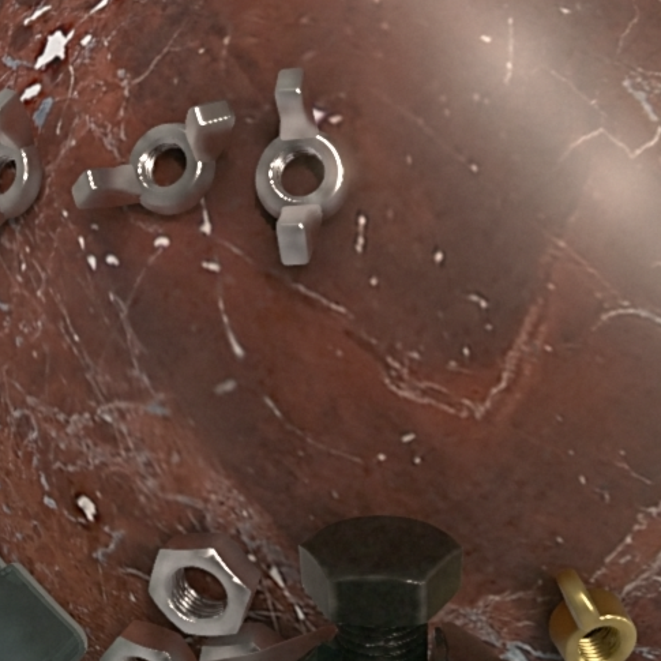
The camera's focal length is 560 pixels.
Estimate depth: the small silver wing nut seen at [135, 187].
4.8 inches
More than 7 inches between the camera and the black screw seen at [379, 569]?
no
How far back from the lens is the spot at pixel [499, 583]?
4.9 inches
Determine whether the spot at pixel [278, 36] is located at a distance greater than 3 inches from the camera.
yes
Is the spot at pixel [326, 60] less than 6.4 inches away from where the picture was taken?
yes
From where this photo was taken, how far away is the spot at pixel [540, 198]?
4.7 inches
